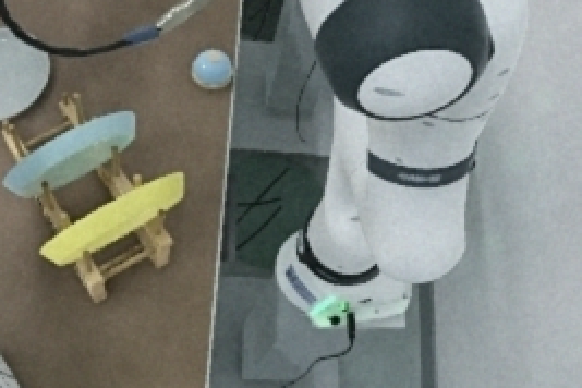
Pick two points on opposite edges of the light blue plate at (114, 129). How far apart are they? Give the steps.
Actual size ≈ 17.0 cm
Opposite edges: (7, 187), (134, 123)
Apparent size = √((134 - 7)² + (187 - 123)²) = 142 px
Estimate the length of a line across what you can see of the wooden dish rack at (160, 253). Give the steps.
Actual size ≈ 11.7 cm
Opposite edges: (83, 281), (167, 235)
Apparent size = √((167 - 83)² + (281 - 235)²) = 96 px
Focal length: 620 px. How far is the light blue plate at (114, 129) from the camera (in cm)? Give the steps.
Distance = focal length × actual size / apparent size = 620 × 17.0 / 142 = 74.2 cm
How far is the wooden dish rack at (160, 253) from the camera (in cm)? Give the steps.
Distance = focal length × actual size / apparent size = 620 × 11.7 / 96 = 75.6 cm
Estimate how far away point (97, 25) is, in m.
1.00
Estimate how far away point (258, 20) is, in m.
2.01
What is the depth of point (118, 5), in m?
1.02
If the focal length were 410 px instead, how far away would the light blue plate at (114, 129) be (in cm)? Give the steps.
Distance = focal length × actual size / apparent size = 410 × 17.0 / 142 = 49.1 cm
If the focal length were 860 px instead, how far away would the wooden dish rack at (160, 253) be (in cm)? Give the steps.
Distance = focal length × actual size / apparent size = 860 × 11.7 / 96 = 104.8 cm
